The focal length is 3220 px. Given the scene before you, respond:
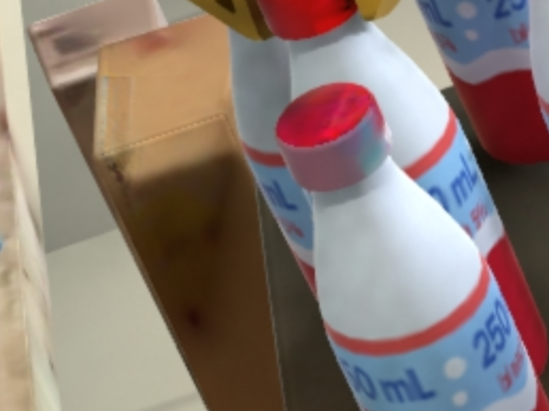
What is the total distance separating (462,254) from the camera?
0.793 m

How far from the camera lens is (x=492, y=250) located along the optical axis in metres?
0.859

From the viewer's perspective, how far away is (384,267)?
2.567ft

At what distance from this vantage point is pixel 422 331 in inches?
30.99

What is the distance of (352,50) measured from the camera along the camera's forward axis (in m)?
0.826

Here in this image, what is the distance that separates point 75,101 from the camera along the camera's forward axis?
1.823 m

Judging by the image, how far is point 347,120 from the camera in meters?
0.770
